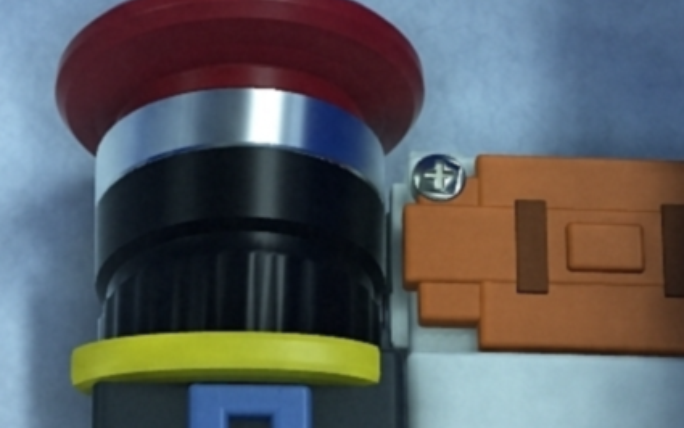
1. Depth-wise, pixel (528, 7) or pixel (240, 340): which comes first?
Pixel (240, 340).
2. depth from camera for the red push button at (184, 127)
(Unit: cm)
38.8 cm.
3. What's the camera depth reading for pixel (342, 226)? (Unit: cm)
38.6 cm.
4. How far is pixel (564, 277) to the red push button at (184, 127)? (Unit: cm)
3.9 cm.
5. I'm checking: pixel (432, 42) further than 110 cm from the camera? (Y/N)
N.
